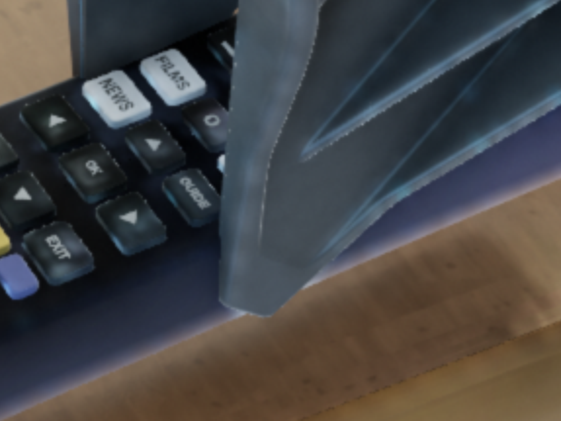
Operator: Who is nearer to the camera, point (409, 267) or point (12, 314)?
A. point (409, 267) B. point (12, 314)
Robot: B
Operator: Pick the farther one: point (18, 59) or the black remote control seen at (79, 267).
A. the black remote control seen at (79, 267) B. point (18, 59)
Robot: B
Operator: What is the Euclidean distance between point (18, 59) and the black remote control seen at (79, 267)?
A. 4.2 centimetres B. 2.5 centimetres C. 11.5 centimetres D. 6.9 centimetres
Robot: C
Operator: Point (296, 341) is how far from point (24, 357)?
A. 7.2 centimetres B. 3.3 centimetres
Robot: A
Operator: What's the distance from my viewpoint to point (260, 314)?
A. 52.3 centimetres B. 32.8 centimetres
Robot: A
